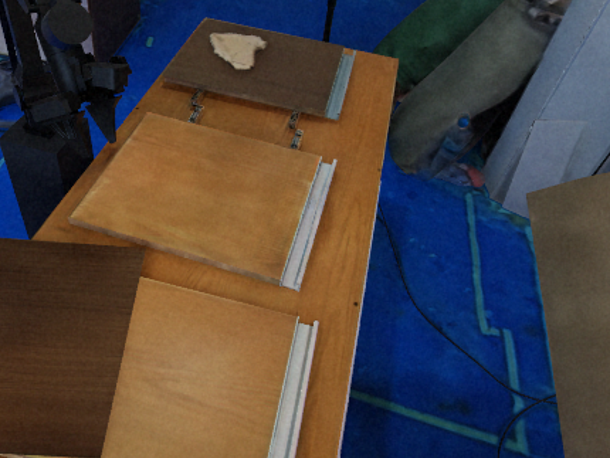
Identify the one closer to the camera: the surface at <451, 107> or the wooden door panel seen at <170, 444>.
The wooden door panel seen at <170, 444> is the nearer one.
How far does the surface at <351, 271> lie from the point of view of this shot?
It's about 1010 millimeters away.
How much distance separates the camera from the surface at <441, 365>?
The camera is 1657 millimeters from the surface at <441, 365>.
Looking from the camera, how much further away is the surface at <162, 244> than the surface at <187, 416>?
Estimated 206 millimeters.
